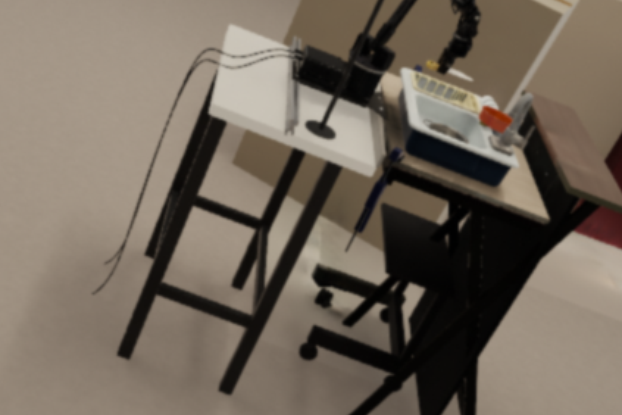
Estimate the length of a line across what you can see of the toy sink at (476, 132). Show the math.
Actual size ~ 30.2 cm
Endpoints: (400, 117), (526, 143)
Size in the image = sqrt((526 - 400)**2 + (143 - 117)**2) = 129 px
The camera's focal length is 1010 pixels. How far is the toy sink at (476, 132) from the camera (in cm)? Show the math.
Depth = focal length * actual size / size in the image = 1010 * 30.2 / 129 = 236.4 cm
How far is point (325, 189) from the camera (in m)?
2.293
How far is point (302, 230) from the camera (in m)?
2.352
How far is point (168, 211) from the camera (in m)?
2.795
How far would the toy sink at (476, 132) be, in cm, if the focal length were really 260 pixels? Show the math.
Depth = focal length * actual size / size in the image = 260 * 30.2 / 129 = 60.9 cm
